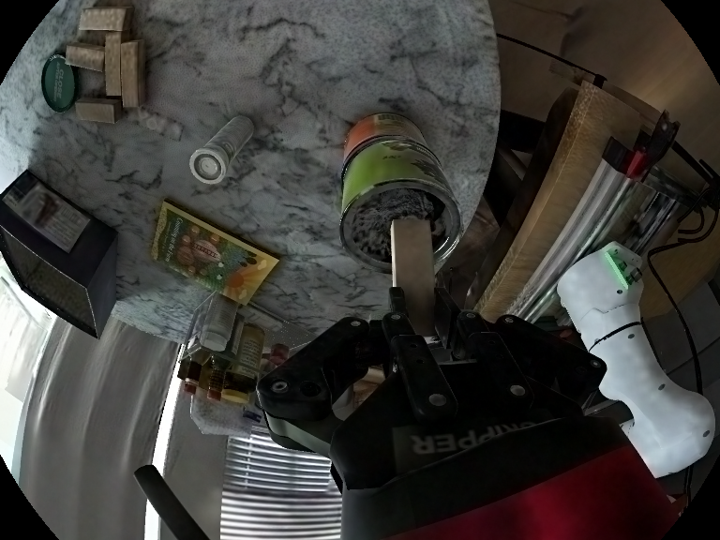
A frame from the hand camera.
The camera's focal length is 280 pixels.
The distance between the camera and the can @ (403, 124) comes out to 224 millimeters.
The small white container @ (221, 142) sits 196 millimeters from the camera.
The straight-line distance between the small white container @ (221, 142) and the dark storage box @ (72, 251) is 346 millimeters.
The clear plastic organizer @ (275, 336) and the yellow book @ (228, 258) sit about 182 millimeters from each other.
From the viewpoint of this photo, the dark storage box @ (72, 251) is 266 millimeters away.
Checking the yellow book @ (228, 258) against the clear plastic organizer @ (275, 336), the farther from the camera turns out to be the clear plastic organizer.
